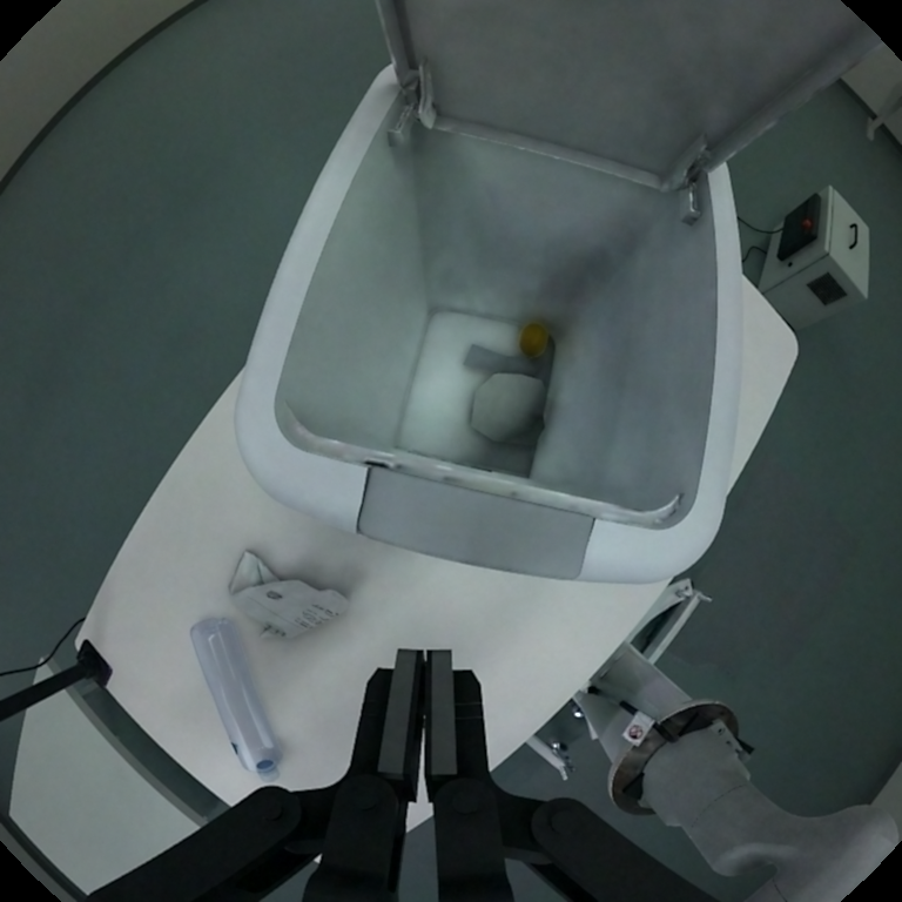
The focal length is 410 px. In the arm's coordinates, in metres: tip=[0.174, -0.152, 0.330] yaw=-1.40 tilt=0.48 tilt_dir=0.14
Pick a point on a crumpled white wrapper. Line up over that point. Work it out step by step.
Crumpled white wrapper: pixel (268, 597)
Going straight down, the gripper lands at: (440, 526)
Offset right in the picture ≈ -0.205 m
Offset up in the picture ≈ -0.088 m
Picture right, in the arm's axes = (cos(yaw), sin(yaw)) = (cos(-1.40), sin(-1.40)) = (0.170, -0.985)
Picture up, in the arm's axes = (-sin(yaw), cos(yaw)) = (0.985, 0.170)
Move = offset right × picture right + offset up × picture up = -0.205 × (0.170, -0.985) + (-0.088) × (0.985, 0.170) = (-0.122, 0.187) m
Target = tip + move = (0.174, -0.152) + (-0.122, 0.187) = (0.052, 0.035) m
Length of the move = √((-0.122)² + 0.187²) = 0.223 m
Already lined up (within 0.02 m)? 0.223 ≥ 0.02, so no
